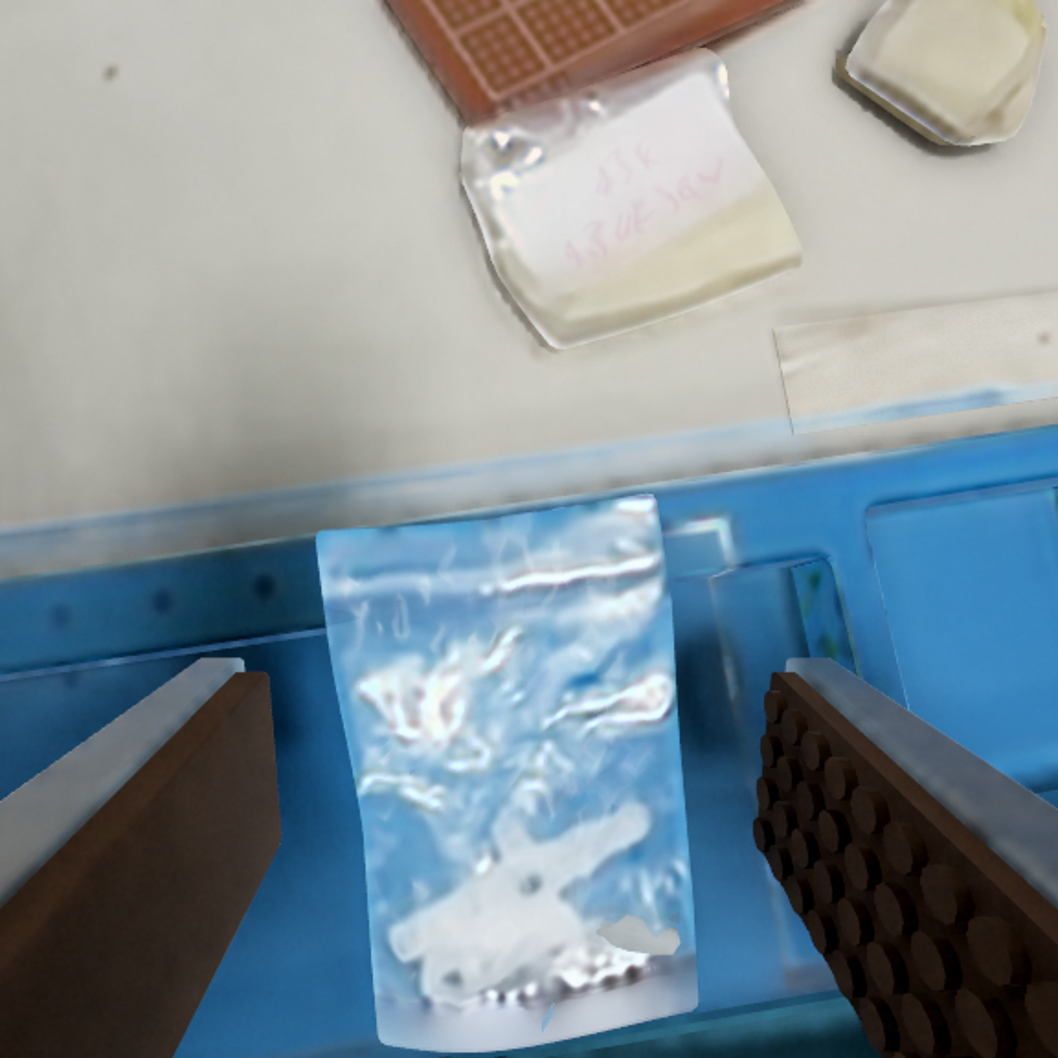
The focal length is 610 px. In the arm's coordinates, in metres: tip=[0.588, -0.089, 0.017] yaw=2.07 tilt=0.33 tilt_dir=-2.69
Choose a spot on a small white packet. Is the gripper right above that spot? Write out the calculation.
Small white packet: at (597, 179)
Where the gripper would land: (512, 733)
Error right in the picture ≈ 0.013 m
Error up in the picture ≈ 0.075 m
Picture right, in the arm's axes = (cos(yaw), sin(yaw)) = (cos(2.07), sin(2.07)) = (-0.479, 0.878)
Picture up, in the arm's axes = (-sin(yaw), cos(yaw)) = (-0.878, -0.479)
Move = error right * picture right + error up * picture up = 0.013 * (-0.479, 0.878) + 0.075 * (-0.878, -0.479) = (-0.072, -0.025) m
New position = tip + move = (0.588, -0.089) + (-0.072, -0.025) = (0.516, -0.114) m
Distance to move = sqrt((-0.072)^2 + (-0.025)^2) = 0.076 m
Lined up (within 0.02 m)? 0.076 >= 0.02, so no
